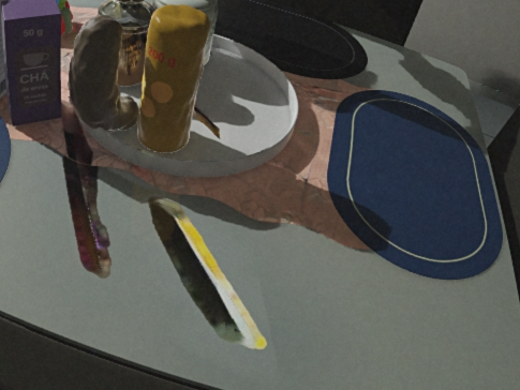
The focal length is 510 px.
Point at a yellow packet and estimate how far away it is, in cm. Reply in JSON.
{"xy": [178, 42], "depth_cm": 55.6}
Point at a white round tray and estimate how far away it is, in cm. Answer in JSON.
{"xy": [254, 115], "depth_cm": 79.2}
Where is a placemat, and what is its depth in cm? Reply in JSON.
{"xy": [454, 223], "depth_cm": 74.3}
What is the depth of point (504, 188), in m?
0.917
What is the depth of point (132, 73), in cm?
73.7
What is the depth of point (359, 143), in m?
0.824
